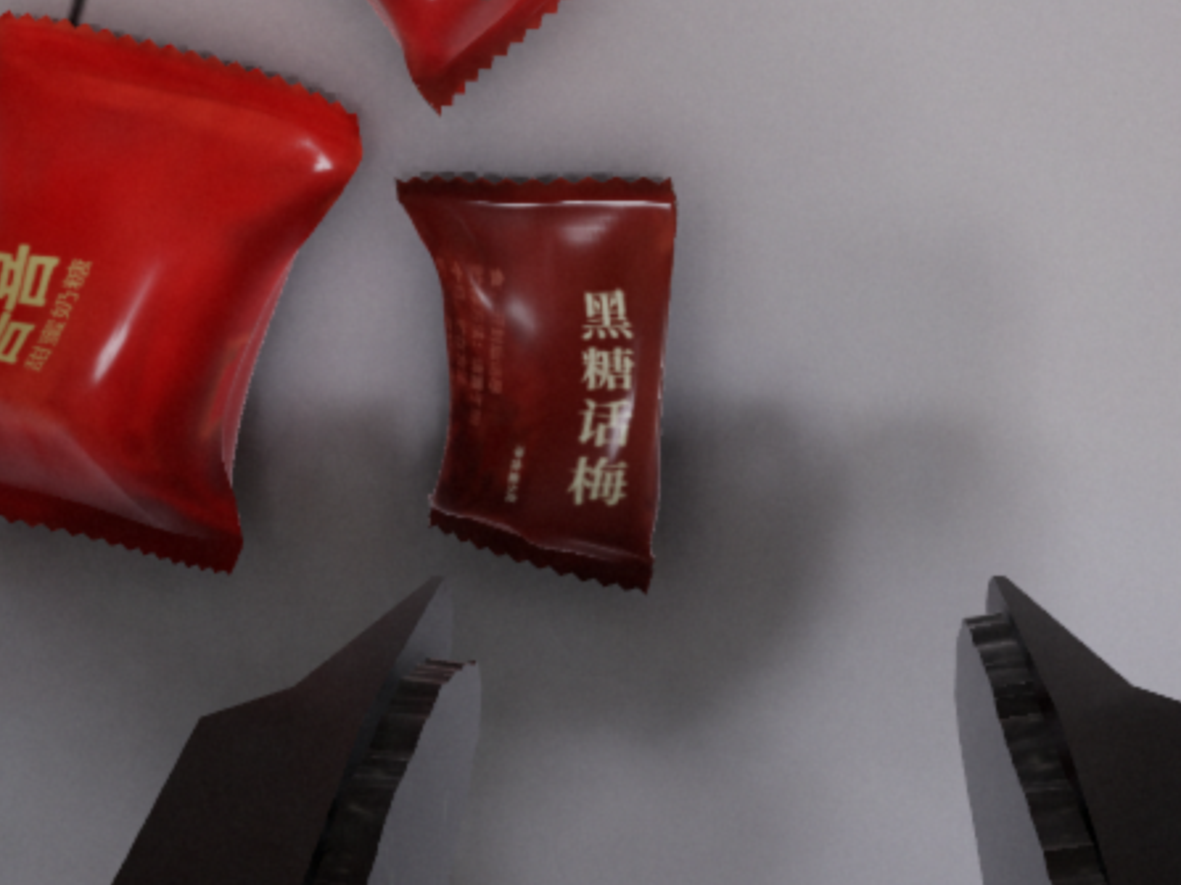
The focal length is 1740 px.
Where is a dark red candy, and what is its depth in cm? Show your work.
Pixel: (548, 302)
Edges: (530, 562), (535, 179)
Size in the image = sqrt((535 - 530)**2 + (562 - 179)**2) = 383 px
Physical size ~ 4.8 cm
Distance from the camera = focal length * physical size / size in the image = 1740 * 4.8 / 383 = 21.8 cm
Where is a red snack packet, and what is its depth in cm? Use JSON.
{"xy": [54, 424], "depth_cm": 19.9}
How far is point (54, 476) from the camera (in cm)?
21.2
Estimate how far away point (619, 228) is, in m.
0.21
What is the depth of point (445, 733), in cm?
13.1
